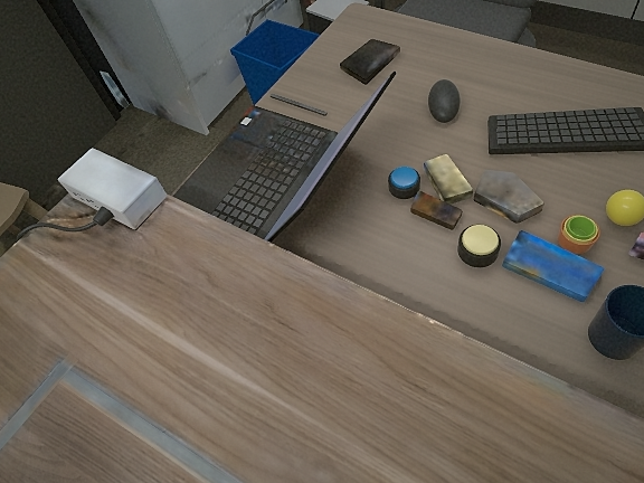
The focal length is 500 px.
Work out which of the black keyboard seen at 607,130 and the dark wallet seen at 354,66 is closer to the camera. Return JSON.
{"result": "black keyboard"}

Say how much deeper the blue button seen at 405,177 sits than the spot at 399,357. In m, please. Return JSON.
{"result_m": 0.305}

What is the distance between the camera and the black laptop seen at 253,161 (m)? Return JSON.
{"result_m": 0.978}

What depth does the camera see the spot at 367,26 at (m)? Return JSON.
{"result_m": 1.191}

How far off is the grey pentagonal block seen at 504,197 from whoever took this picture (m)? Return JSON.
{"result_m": 0.837}

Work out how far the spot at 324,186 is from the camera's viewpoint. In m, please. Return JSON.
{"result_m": 0.940}

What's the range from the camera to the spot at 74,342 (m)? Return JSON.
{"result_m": 0.650}

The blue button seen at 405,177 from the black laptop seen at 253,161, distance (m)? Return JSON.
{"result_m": 0.300}

